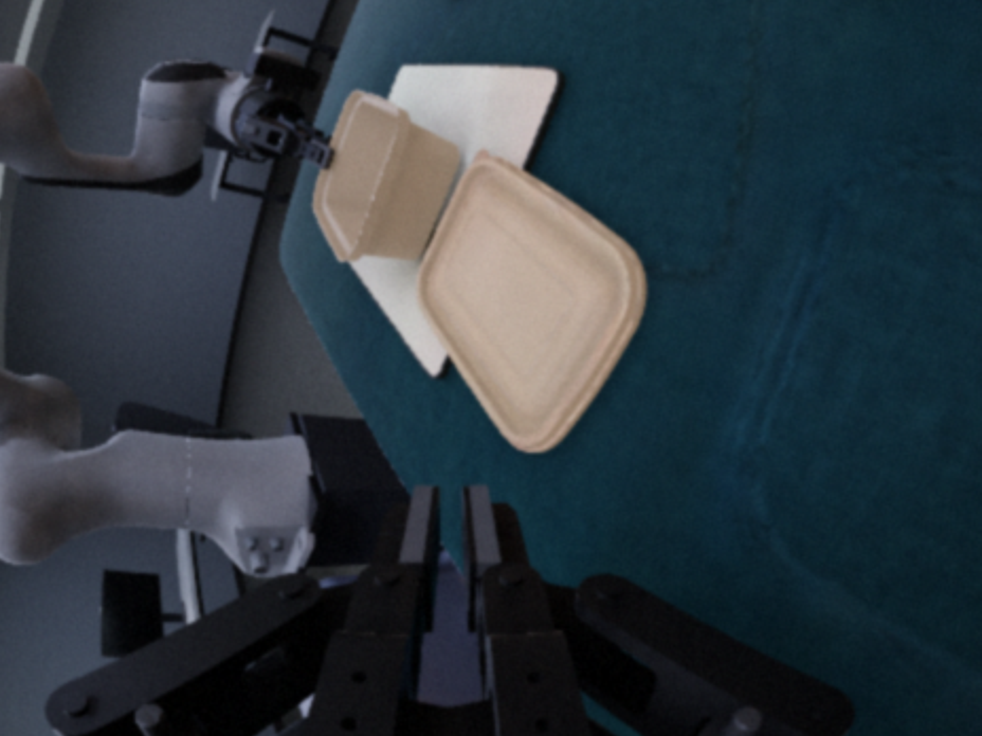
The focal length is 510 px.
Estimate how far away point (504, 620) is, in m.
0.079
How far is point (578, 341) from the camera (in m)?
0.239
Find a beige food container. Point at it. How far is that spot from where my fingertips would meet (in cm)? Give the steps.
Where the fingertips would meet: at (451, 527), depth ≈ 12.9 cm
Beige food container: at (403, 206), depth ≈ 35.4 cm
Forward = object depth − fingertip depth = 35.4 − 12.9 = 22.5 cm
Right of the fingertips ≈ -3.6 cm
Down from the fingertips ≈ -13.2 cm
Straight-line distance = √(forward² + right² + down²) = √(22.5² + (-3.6)² + (-13.2)²) = 26.3 cm
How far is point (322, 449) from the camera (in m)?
0.578
